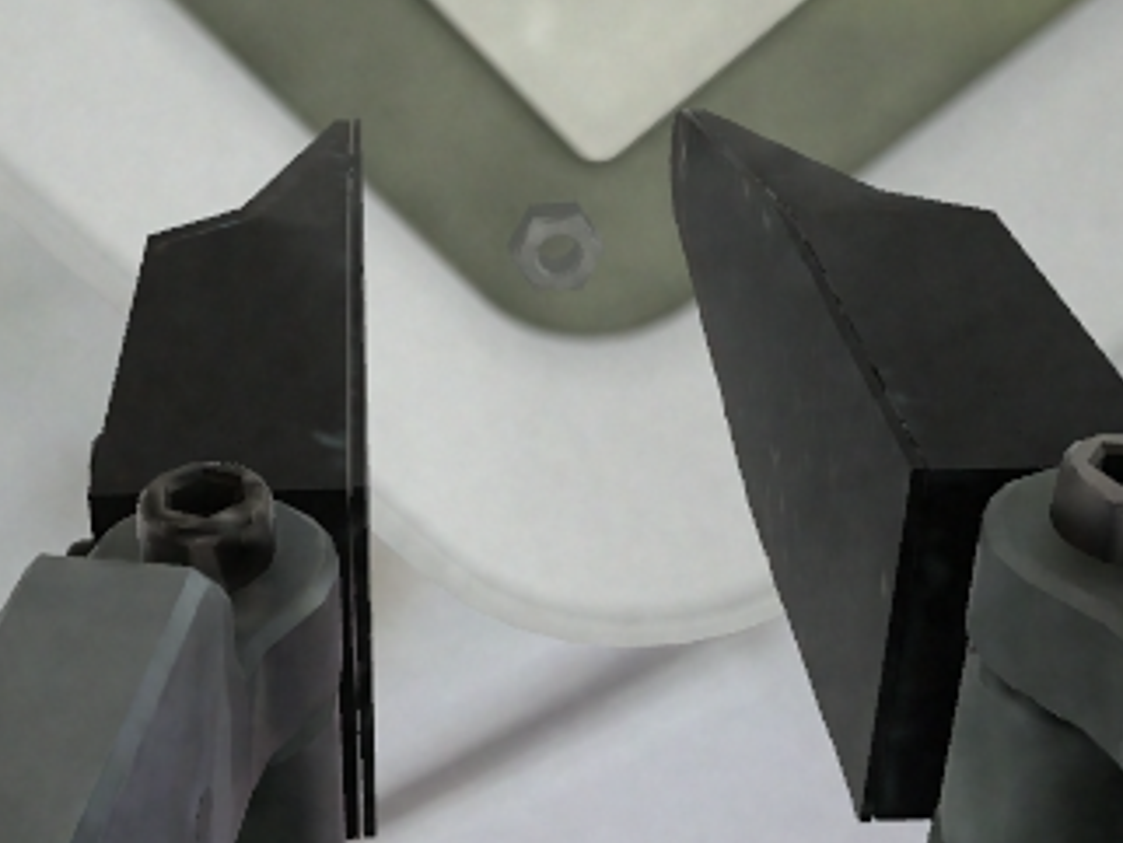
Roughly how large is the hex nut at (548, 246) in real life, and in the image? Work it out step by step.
Real size ≈ 1.2 cm
Endpoints: (507, 250), (604, 243)
Apparent size = √((604 − 507)² + (250 − 243)²) = 97 px
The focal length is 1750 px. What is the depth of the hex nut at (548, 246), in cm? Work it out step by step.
Distance = focal length × real size / apparent size = 1750 × 1.2 / 97 = 21.6 cm
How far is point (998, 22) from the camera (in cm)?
20.3
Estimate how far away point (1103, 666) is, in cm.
6.5
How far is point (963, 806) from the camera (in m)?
0.07
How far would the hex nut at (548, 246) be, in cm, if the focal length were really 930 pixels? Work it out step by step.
Distance = focal length × real size / apparent size = 930 × 1.2 / 97 = 11.5 cm
